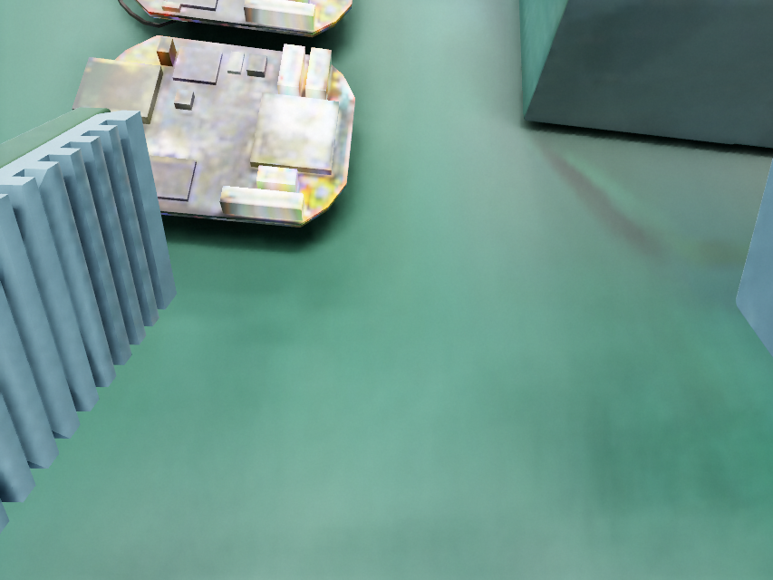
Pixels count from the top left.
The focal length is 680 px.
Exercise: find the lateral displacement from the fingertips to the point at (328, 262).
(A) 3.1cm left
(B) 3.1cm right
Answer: (A)
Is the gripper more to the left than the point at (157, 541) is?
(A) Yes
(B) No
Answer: (B)
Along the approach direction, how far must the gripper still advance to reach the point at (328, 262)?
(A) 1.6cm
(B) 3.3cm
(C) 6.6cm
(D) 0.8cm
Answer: (C)
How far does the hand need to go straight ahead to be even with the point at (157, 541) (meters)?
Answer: 0.013m
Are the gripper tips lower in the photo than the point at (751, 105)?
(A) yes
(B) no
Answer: (A)
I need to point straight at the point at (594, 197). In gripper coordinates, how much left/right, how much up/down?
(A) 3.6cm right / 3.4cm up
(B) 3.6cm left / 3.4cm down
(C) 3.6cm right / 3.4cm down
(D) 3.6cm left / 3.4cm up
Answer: (C)
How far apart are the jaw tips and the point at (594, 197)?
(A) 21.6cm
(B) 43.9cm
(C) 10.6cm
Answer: (C)
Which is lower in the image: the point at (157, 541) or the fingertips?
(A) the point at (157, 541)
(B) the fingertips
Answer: (A)
